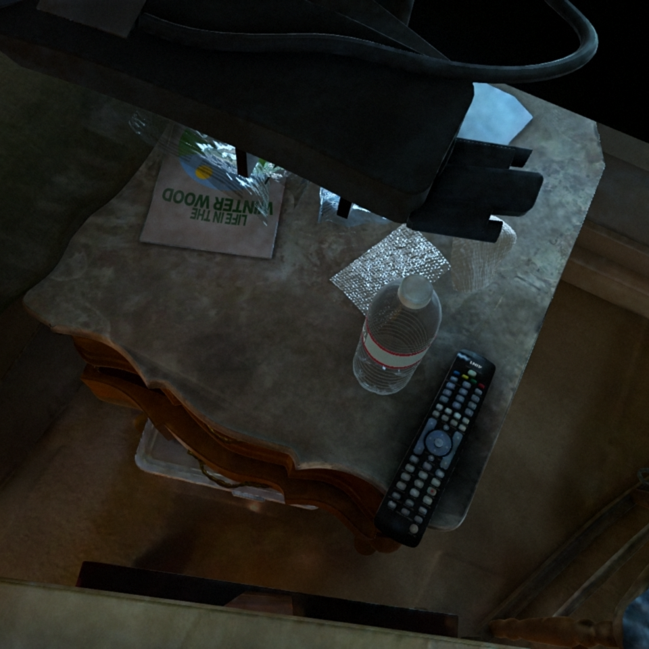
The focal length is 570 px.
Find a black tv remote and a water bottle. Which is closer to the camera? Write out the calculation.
Black tv remote: at (416, 495), depth ≈ 56.1 cm
Water bottle: at (401, 353), depth ≈ 49.3 cm
Comparison: 49.3 < 56.1
Closer: water bottle
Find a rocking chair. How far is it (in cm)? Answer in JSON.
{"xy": [578, 633], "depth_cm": 79.3}
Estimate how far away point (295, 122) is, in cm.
13.7
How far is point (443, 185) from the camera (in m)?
0.149
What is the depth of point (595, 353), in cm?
127.7
